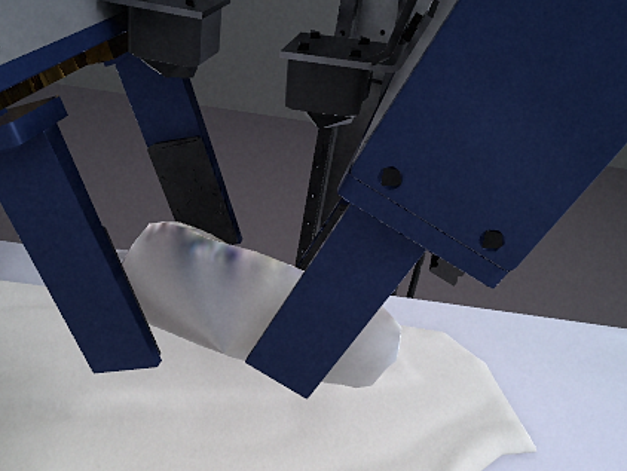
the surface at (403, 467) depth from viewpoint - 0.43 m
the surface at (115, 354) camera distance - 0.24 m
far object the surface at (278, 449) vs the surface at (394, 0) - the surface at (394, 0)
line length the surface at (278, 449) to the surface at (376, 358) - 0.19 m
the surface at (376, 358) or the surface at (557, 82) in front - the surface at (557, 82)
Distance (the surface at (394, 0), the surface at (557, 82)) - 0.71 m
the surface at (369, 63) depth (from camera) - 0.22 m
